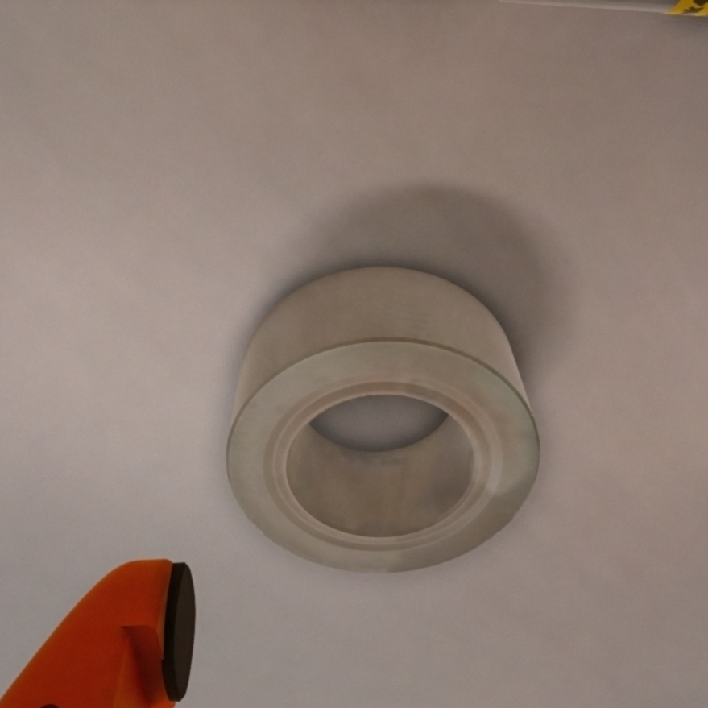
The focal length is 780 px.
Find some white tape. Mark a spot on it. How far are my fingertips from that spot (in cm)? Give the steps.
Where the fingertips would meet: at (334, 561), depth ≈ 6.8 cm
White tape: at (303, 346), depth ≈ 9.8 cm
Forward = object depth − fingertip depth = 9.8 − 6.8 = 3.0 cm
Right of the fingertips ≈ -0.3 cm
Down from the fingertips ≈ -2.0 cm
Total distance = √(forward² + right² + down²) = √(3.0² + (-0.3)² + (-2.0)²) = 3.6 cm
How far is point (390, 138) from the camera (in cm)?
10.0
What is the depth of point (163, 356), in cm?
12.0
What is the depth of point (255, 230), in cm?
10.7
